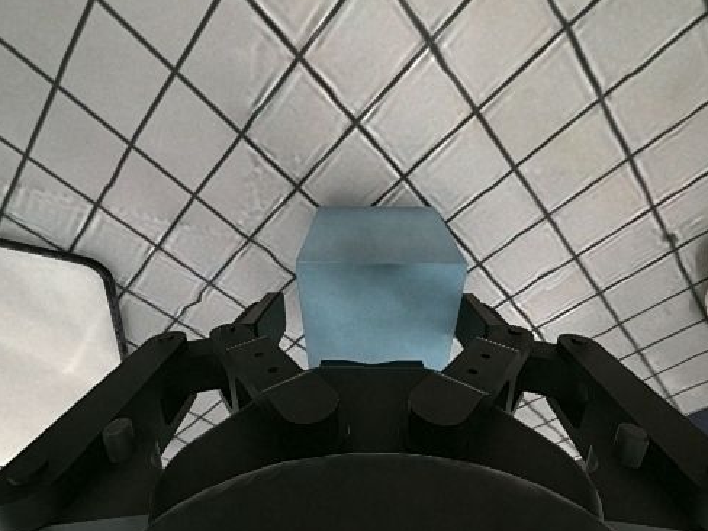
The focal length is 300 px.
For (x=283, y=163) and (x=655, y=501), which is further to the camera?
(x=283, y=163)

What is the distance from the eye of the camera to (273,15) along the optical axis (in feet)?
0.449

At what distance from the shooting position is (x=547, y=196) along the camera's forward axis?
6.73 inches

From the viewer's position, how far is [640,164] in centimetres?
16.0

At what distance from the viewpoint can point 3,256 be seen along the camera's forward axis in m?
0.199

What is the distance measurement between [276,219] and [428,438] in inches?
6.11

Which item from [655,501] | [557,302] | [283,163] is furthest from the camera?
[557,302]

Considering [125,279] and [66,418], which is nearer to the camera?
[66,418]

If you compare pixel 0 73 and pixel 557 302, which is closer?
pixel 0 73

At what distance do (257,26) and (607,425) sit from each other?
0.194 meters

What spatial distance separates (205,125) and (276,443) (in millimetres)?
160

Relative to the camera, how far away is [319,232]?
0.474 ft

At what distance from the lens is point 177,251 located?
0.652ft

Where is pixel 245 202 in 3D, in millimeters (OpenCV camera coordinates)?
(-64, -37, 180)

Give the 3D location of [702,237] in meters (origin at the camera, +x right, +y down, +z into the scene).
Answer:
(0.217, -0.018, 0.179)

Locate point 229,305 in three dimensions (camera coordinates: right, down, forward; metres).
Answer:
(-0.089, 0.029, 0.219)

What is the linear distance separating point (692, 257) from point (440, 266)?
0.645ft

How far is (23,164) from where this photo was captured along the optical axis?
0.574 ft

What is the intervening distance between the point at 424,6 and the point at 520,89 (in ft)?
0.193

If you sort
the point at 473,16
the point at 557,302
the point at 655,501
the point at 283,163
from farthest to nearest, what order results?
the point at 557,302 → the point at 283,163 → the point at 473,16 → the point at 655,501

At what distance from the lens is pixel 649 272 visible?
19.2 cm

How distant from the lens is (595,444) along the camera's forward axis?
66 mm

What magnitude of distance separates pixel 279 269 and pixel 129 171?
0.322 feet
